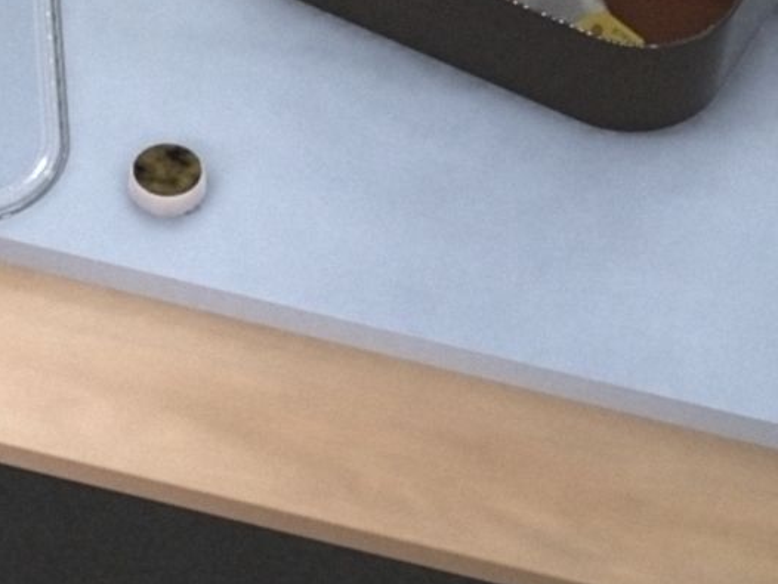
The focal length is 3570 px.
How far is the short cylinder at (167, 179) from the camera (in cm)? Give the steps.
Physical size: about 3.6 cm
Opposite edges: (130, 179), (205, 179)
Size in pixels = 205 - 130 = 75 px
Depth = focal length * physical size / size in pixels = 3570 * 3.6 / 75 = 171.4 cm
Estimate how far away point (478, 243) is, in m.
1.687
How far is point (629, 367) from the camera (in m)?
1.640
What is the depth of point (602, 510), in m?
1.609
